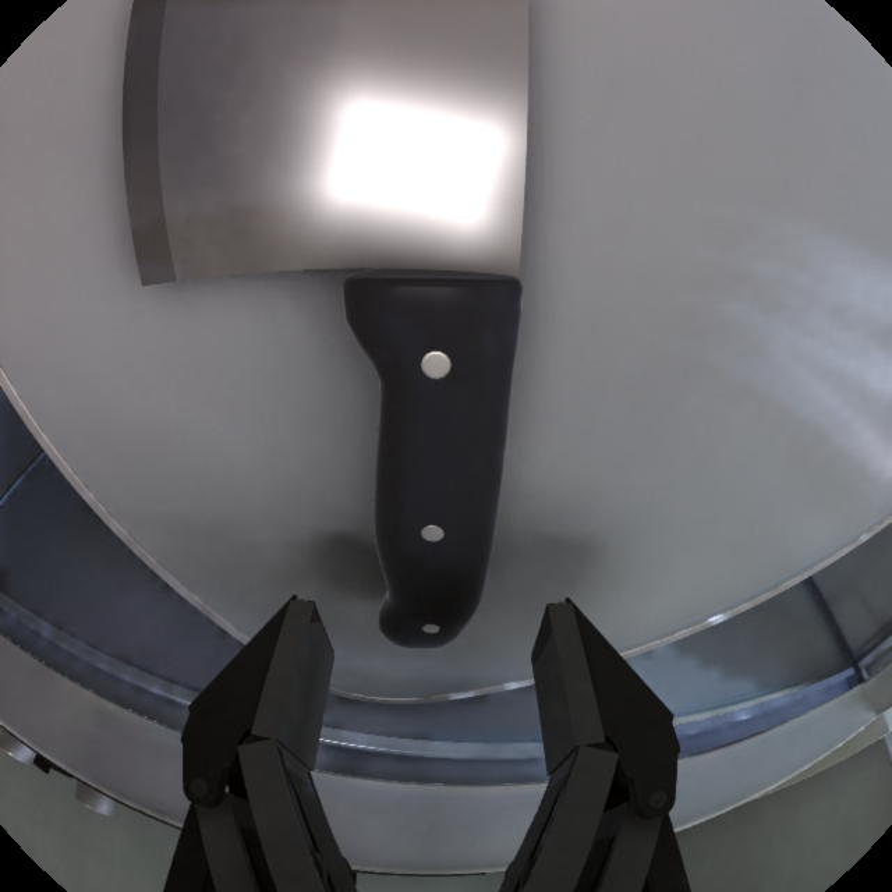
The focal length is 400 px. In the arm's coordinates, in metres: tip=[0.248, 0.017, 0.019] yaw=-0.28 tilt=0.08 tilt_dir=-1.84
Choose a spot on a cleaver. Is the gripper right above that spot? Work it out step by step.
Cleaver: pixel (291, 95)
Going straight down, the gripper lands at: (431, 608)
Offset right in the picture ≈ -0.023 m
Offset up in the picture ≈ 0.118 m
Picture right, in the arm's axes = (cos(yaw), sin(yaw)) = (cos(-0.28), sin(-0.28)) = (0.961, -0.276)
Picture up, in the arm's axes = (-sin(yaw), cos(yaw)) = (0.276, 0.961)
Move = offset right × picture right + offset up × picture up = -0.023 × (0.961, -0.276) + 0.118 × (0.276, 0.961) = (0.010, 0.120) m
Target = tip + move = (0.248, 0.017) + (0.010, 0.120) = (0.258, 0.137) m
Distance to move = √(0.010² + 0.120²) = 0.120 m
Lined up (within 0.02 m)? 0.120 ≥ 0.02, so no
